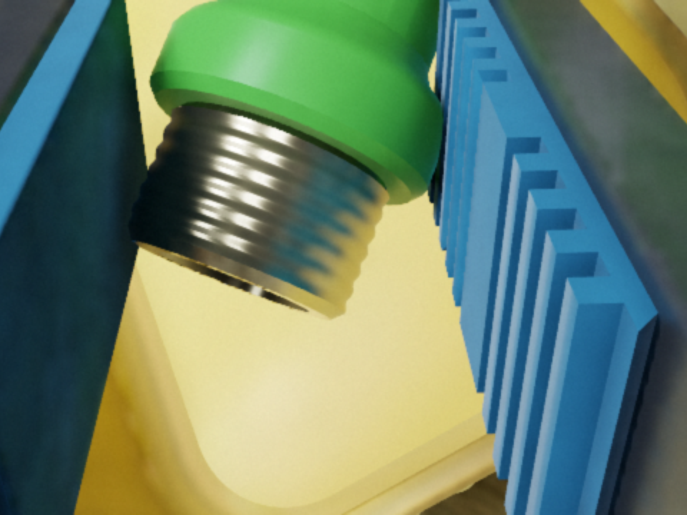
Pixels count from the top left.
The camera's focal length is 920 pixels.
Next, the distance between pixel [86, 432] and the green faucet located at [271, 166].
roughly 2.5 cm
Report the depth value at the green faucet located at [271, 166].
roughly 7.1 cm
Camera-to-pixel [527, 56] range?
roughly 6.2 cm
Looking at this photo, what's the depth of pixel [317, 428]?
roughly 22.6 cm
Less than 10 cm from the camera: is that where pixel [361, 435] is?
no
